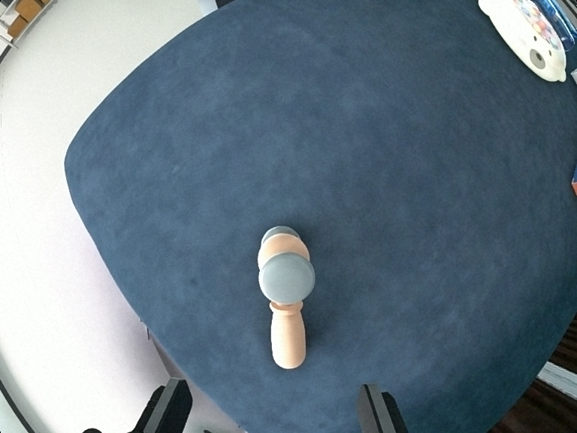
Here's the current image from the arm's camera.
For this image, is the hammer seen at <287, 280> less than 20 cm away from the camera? yes
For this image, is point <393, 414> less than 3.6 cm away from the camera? no
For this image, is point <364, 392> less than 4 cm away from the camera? no
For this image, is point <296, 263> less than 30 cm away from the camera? yes
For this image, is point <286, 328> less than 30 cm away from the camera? yes
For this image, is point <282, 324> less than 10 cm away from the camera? no
